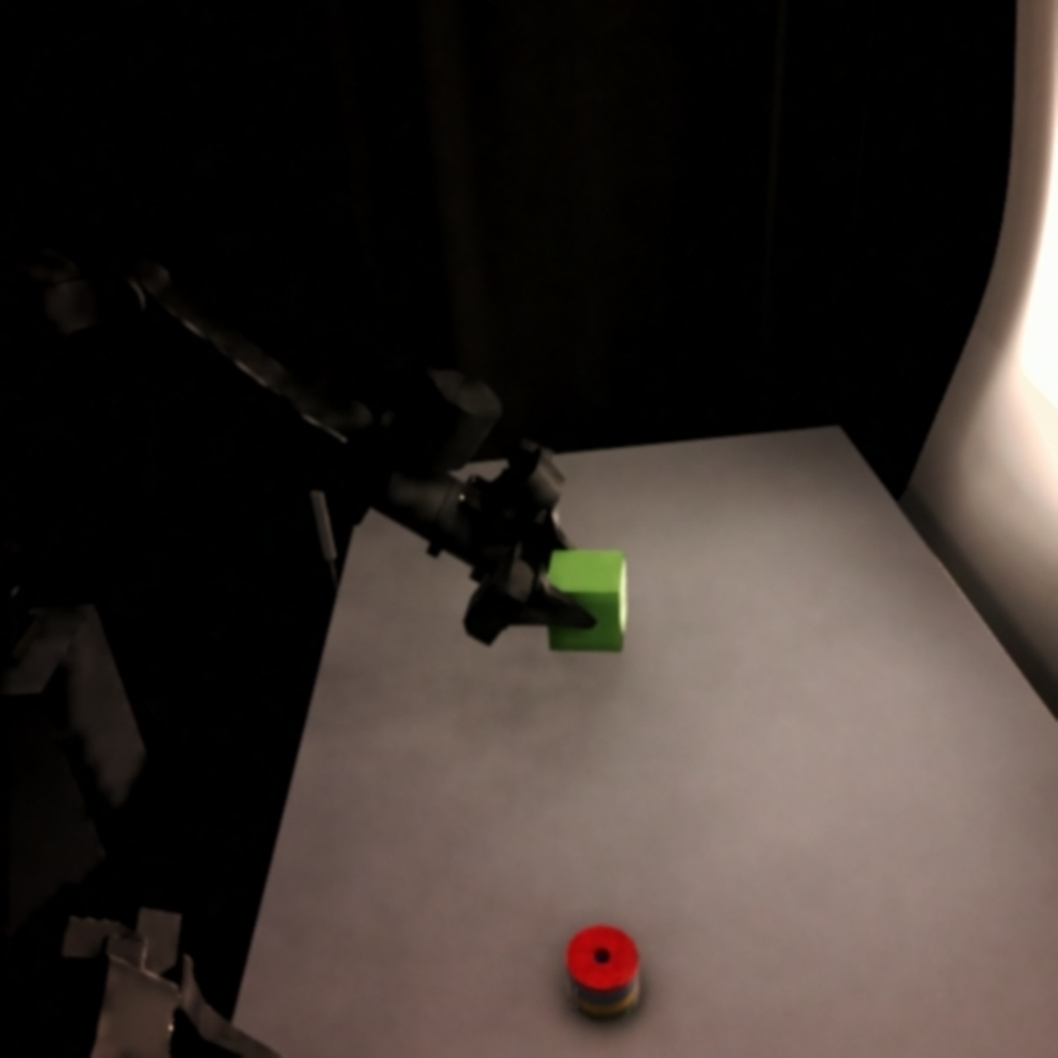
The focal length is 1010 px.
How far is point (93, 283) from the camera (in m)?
0.732
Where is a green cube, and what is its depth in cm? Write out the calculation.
Position in the image: (602, 594)
Edges: (585, 651), (588, 550)
Apparent size = √((588 - 585)² + (651 - 550)²) = 101 px
Actual size ≈ 8.4 cm
Distance = focal length × actual size / apparent size = 1010 × 8.4 / 101 = 84.0 cm
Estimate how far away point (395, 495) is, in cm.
78.5
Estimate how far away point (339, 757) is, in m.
0.808
